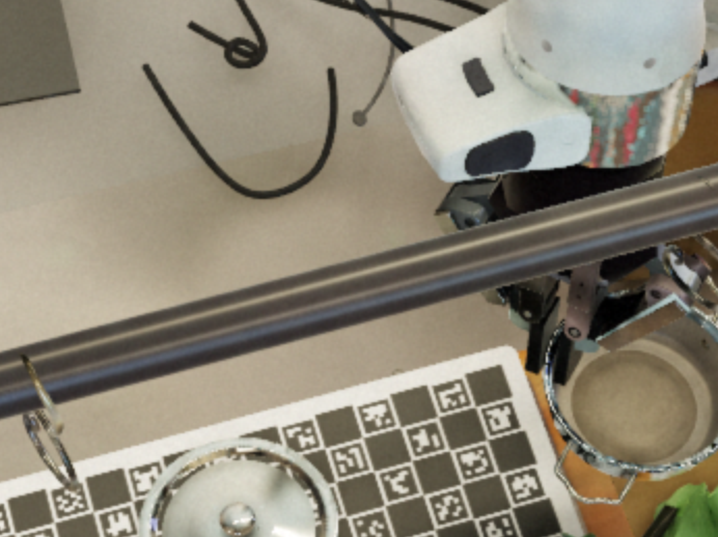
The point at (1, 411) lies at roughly 0.9 m from the camera.
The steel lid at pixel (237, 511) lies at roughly 1.4 m from the camera.
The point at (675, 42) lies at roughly 1.2 m from the camera.
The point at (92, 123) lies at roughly 2.3 m from the camera.
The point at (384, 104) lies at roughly 2.3 m from the camera.
